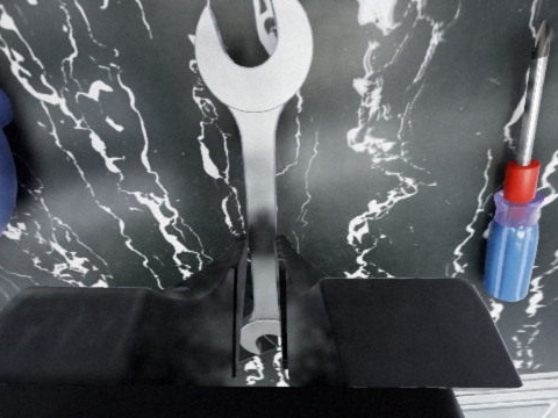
[request] How much farther into the scene does the surface at [77, 224] lie than the silver wrench @ [260, 93] in cm?
[reply] 8.3 centimetres
[request] How much farther into the scene does the surface at [66, 233] lie than the surface at [419, 73] in cm?
[reply] 4.5 centimetres
[request] How much farther into the scene does the surface at [138, 221] lie than the surface at [263, 293] in cm?
[reply] 2.6 centimetres
[request] How much farther into the scene does the surface at [557, 266] lie than the surface at [154, 110] in cm?
[reply] 8.0 centimetres
[request] The silver wrench @ [260, 93] is how far from the surface at [557, 266] in cm?
[reply] 29.8 centimetres
